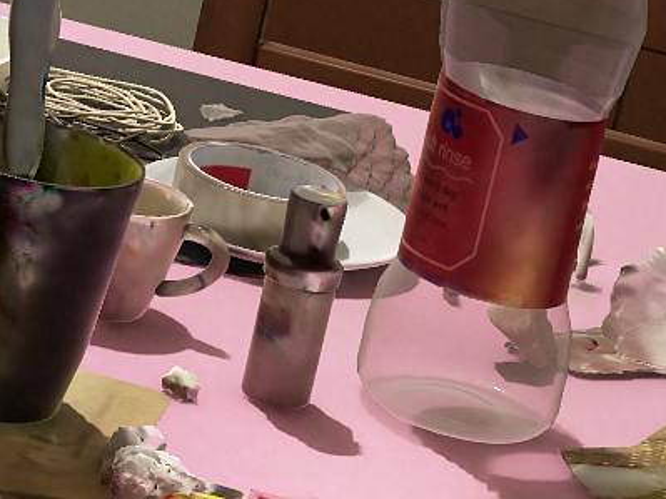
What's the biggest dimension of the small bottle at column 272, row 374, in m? ~0.05 metres
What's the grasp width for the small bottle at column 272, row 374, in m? ~0.03 metres
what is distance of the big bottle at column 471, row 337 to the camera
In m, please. ~1.37 metres
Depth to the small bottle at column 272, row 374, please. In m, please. ~1.37 metres
